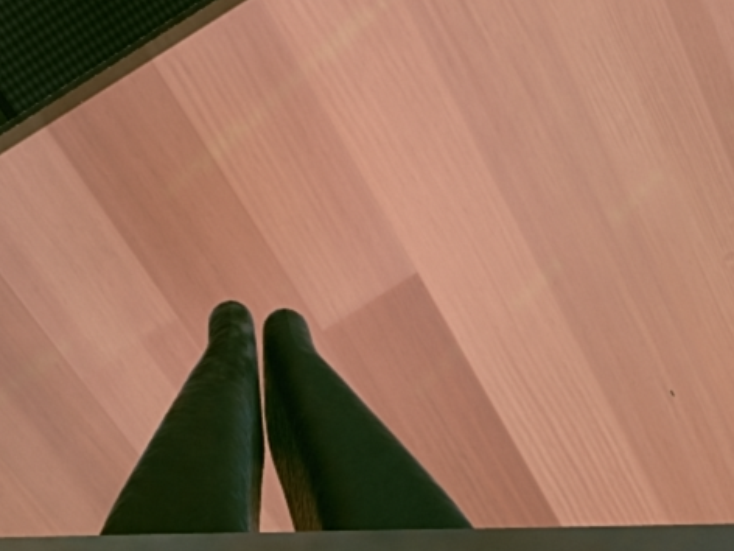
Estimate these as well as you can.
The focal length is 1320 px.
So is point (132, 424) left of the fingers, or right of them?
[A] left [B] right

A

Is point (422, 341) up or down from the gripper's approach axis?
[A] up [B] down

B

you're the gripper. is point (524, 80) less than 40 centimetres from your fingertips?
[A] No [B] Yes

B

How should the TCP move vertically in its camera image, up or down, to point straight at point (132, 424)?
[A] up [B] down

B

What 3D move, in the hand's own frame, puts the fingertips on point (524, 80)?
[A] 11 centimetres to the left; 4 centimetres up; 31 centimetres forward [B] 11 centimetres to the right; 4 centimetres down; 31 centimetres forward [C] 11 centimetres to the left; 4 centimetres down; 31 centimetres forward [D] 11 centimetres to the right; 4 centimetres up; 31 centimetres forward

B

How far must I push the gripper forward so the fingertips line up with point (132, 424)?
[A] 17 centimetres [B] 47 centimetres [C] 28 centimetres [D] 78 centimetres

C

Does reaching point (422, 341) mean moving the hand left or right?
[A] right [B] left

A

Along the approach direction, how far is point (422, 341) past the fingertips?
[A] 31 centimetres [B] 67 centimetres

A

